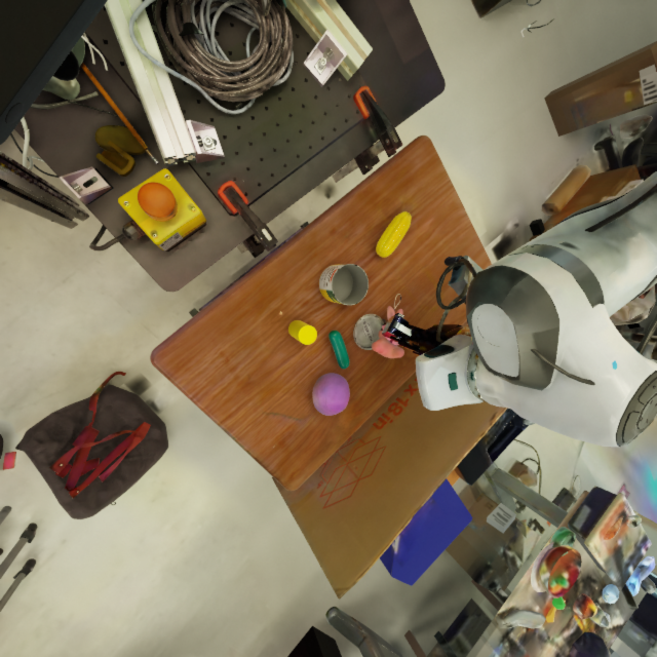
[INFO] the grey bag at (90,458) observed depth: 94.1 cm
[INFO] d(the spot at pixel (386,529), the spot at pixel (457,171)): 153.0 cm
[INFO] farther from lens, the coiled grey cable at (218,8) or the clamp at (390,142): The clamp
